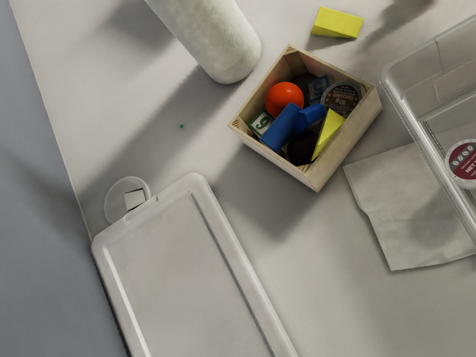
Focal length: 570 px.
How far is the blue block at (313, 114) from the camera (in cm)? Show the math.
Real size ≈ 3.9 cm
Edge pixels: (295, 124), (325, 109)
Apparent size = √((325 - 295)² + (124 - 109)²) = 34 px
Depth = focal length × real size / apparent size = 570 × 3.9 / 34 = 65.4 cm
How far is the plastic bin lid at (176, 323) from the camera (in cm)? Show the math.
Real size ≈ 20.2 cm
Edge pixels: (128, 349), (259, 281)
Apparent size = √((259 - 128)² + (349 - 281)²) = 148 px
Depth = focal length × real size / apparent size = 570 × 20.2 / 148 = 77.8 cm
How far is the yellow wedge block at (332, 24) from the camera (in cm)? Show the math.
Real size ≈ 6.0 cm
Edge pixels: (315, 19), (359, 32)
Apparent size = √((359 - 315)² + (32 - 19)²) = 46 px
Depth = focal length × real size / apparent size = 570 × 6.0 / 46 = 74.3 cm
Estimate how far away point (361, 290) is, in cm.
66.6
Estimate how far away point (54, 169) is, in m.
0.883
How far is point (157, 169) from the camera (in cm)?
84.1
